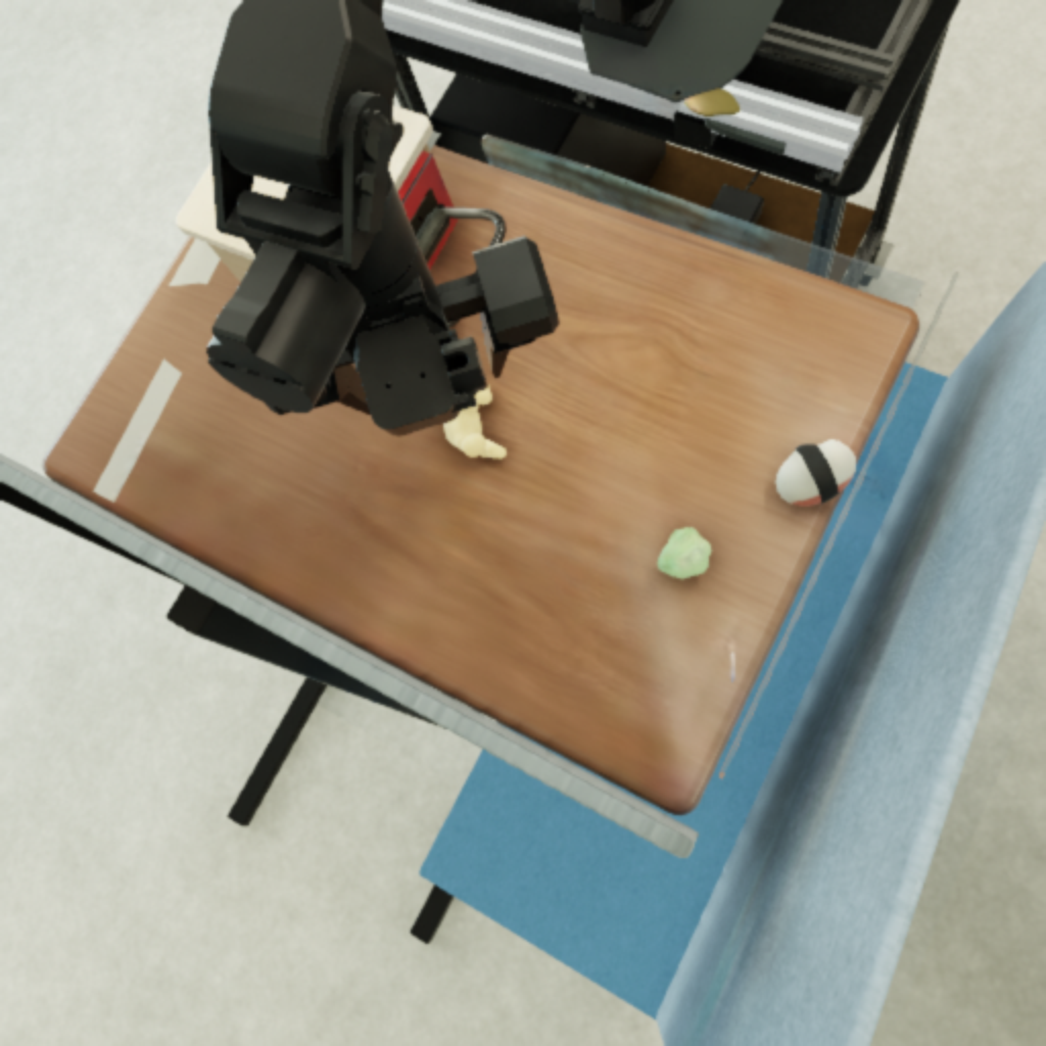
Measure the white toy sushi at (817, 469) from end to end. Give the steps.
Actual span ≈ 5.3 cm
Edge pixels: (786, 501), (843, 444)
Span in the image = √((843 − 786)² + (501 − 444)²) = 81 px
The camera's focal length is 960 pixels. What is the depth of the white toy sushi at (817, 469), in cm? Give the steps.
Distance from the camera = focal length × actual span / span in the image = 960 × 5.3 / 81 = 62.8 cm
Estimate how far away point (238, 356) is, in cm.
45.3
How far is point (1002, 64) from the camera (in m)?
1.498
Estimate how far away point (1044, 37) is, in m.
1.498
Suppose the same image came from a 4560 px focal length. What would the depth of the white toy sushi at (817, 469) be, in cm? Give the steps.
Distance from the camera = focal length × actual span / span in the image = 4560 × 5.3 / 81 = 298.4 cm
